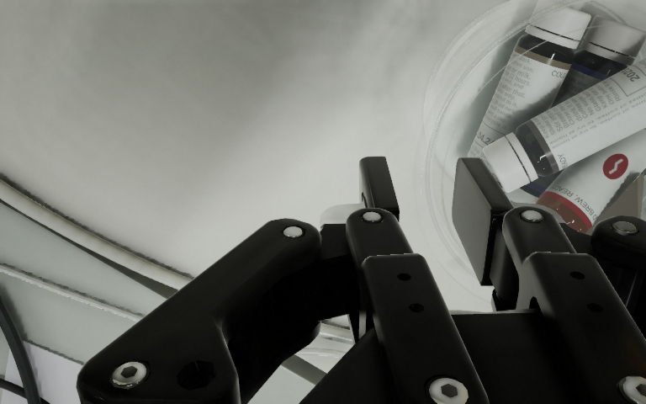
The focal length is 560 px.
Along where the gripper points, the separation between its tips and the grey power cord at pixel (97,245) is 9.6 cm.
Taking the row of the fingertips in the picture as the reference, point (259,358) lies below it.
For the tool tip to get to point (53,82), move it 15.5 cm left, 0.4 cm up and 10.5 cm forward.
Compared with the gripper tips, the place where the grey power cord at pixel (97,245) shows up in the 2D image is lower.
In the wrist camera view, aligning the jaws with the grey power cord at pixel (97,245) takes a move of 14.6 cm left and 7.9 cm down.
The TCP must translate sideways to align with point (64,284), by 17.3 cm left.
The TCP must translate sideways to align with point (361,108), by 1.1 cm left.
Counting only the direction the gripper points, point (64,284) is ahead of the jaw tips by 10.3 cm.
